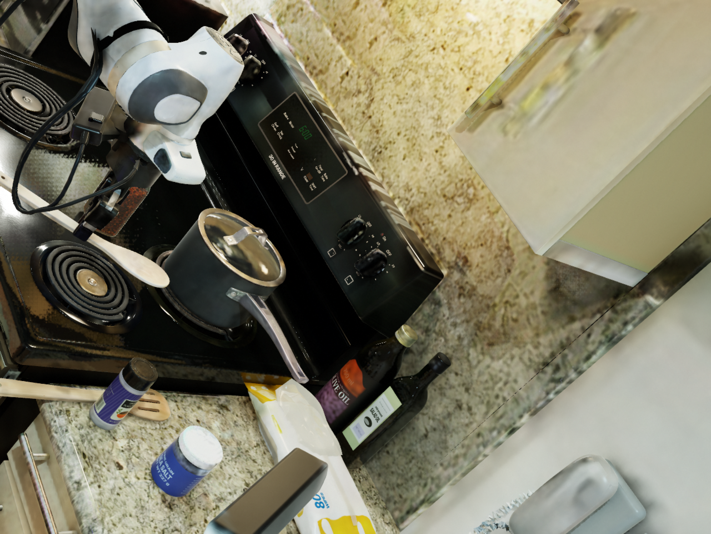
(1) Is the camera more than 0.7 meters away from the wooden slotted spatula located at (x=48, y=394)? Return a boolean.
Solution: true
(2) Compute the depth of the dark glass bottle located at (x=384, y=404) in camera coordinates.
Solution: 1.59 meters
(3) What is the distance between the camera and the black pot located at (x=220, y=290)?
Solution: 1.51 meters
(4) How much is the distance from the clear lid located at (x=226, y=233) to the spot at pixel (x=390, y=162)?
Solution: 0.38 meters
